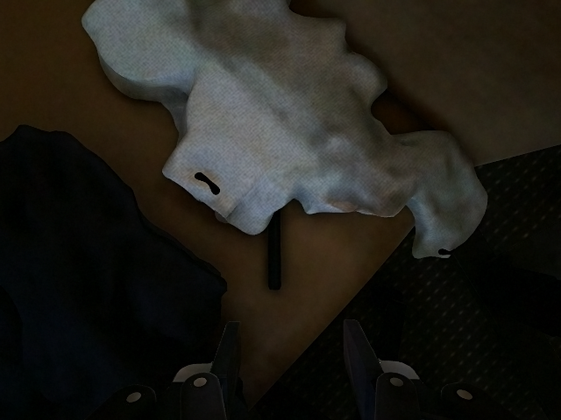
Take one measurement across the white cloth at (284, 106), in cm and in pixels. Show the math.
True size ≈ 16.4 cm
Endpoints: (267, 224), (298, 14)
Size in pixels = √((298 - 267)² + (224 - 14)²) = 212 px
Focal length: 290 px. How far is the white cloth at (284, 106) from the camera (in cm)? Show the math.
Depth = focal length × true size / size in pixels = 290 × 16.4 / 212 = 22.4 cm
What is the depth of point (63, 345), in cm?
16.7
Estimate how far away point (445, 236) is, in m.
0.267
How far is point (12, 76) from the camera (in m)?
0.264
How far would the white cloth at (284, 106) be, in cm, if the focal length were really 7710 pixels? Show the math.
Depth = focal length × true size / size in pixels = 7710 × 16.4 / 212 = 596.4 cm
